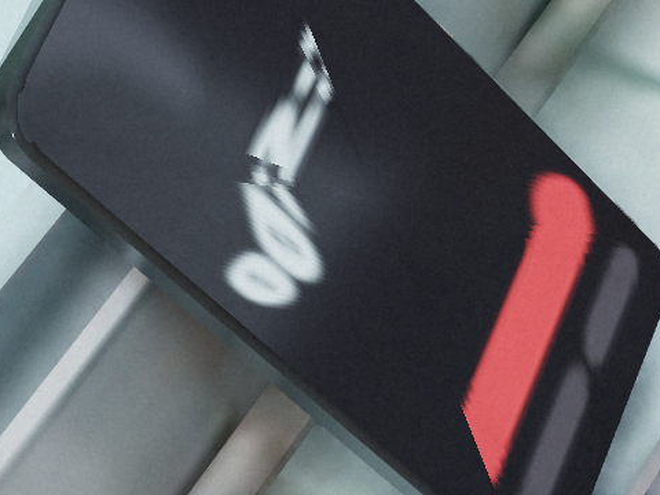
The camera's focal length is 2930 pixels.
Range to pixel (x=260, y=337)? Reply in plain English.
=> 477 mm from the camera.
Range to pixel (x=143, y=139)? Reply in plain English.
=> 461 mm from the camera.
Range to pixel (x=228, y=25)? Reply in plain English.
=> 474 mm from the camera.
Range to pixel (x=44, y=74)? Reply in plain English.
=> 447 mm from the camera.
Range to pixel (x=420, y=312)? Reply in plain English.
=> 504 mm from the camera.
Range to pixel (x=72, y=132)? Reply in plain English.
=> 450 mm from the camera.
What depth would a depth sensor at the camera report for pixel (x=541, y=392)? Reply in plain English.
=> I'd say 525 mm.
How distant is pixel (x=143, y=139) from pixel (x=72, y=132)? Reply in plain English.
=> About 15 mm.
